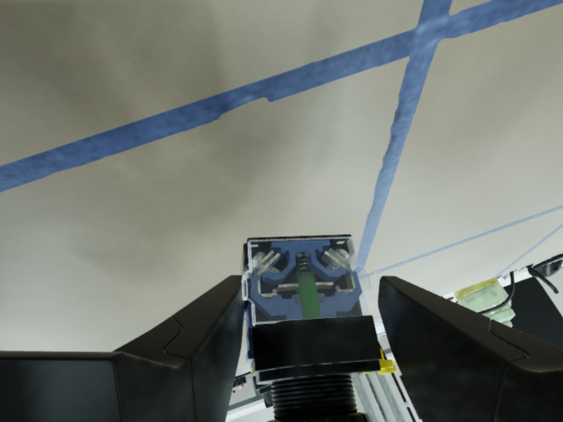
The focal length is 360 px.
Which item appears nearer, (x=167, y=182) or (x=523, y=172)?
(x=167, y=182)

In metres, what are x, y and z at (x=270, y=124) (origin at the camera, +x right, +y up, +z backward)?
(-0.004, 0.030, -0.126)

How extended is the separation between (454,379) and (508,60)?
4.90 inches

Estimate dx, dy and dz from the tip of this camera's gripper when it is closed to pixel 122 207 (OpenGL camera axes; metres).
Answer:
(-0.069, 0.026, -0.025)

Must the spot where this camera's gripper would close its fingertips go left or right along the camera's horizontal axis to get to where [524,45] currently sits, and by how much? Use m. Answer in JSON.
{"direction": "right", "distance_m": 0.082}

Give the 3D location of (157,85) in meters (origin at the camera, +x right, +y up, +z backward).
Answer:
(-0.035, 0.035, -0.098)

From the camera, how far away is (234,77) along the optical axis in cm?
10.5

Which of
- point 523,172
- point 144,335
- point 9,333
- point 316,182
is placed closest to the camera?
point 144,335

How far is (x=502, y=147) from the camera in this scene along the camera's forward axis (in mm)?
201

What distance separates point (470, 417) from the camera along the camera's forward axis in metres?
0.068

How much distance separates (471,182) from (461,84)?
10.1cm

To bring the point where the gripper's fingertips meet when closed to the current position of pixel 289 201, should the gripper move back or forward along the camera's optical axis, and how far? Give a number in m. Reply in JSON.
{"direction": "forward", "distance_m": 0.064}

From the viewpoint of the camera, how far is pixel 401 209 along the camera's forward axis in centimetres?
22.7

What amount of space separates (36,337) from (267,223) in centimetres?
15.8

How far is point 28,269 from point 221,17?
13.4cm

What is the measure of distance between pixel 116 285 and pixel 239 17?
0.152m

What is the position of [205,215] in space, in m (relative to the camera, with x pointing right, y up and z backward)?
(-0.034, -0.002, -0.160)

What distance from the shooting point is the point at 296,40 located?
10.2 cm

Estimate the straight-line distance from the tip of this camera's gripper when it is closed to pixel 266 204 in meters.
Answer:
0.066

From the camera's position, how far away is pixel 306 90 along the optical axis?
0.119 metres

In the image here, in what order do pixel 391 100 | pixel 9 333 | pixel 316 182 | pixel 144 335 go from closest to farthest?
pixel 144 335
pixel 391 100
pixel 316 182
pixel 9 333

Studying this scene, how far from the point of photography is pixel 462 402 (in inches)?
2.77

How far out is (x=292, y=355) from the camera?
0.088 metres

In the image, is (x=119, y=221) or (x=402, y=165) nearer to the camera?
(x=119, y=221)

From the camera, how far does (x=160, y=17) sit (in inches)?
3.29

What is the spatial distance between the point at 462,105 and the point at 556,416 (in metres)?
0.133
